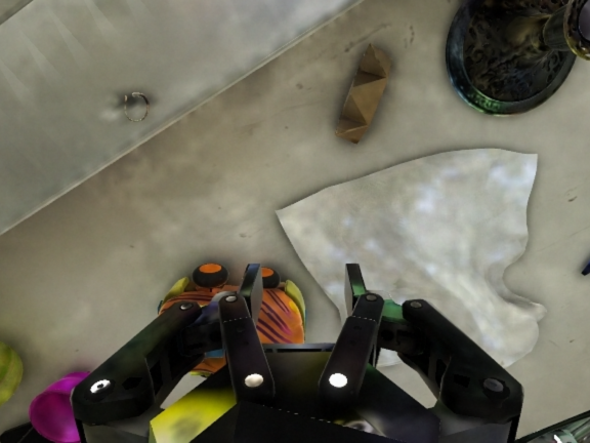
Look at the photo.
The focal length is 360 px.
1. Distance of the wooden block at column 372, row 86 from the lens?
1: 9.5 inches 2: 4.4 inches 3: 20.5 inches 4: 2.0 inches
1
2. What's the camera's distance to point column 127, row 385?
1: 1.2 inches 2: 2.4 inches 3: 4.5 inches
3
3. Which one is closer up, point column 538, row 381 or point column 488, row 59?
1: point column 488, row 59 2: point column 538, row 381
1
4. In this picture, how far from the camera is point column 312, row 227?
1: 5.8 inches 2: 11.4 inches
2
5. which is deeper point column 407, row 19 or point column 351, row 390
1: point column 351, row 390 2: point column 407, row 19
2
6. Estimate depth: point column 322, row 103.
1: 2.3 inches 2: 10.5 inches 3: 5.0 inches
2
7. Q: distance between the wooden block at column 372, row 86 and point column 127, row 385?
1: 4.5 inches 2: 8.6 inches 3: 16.3 inches
2
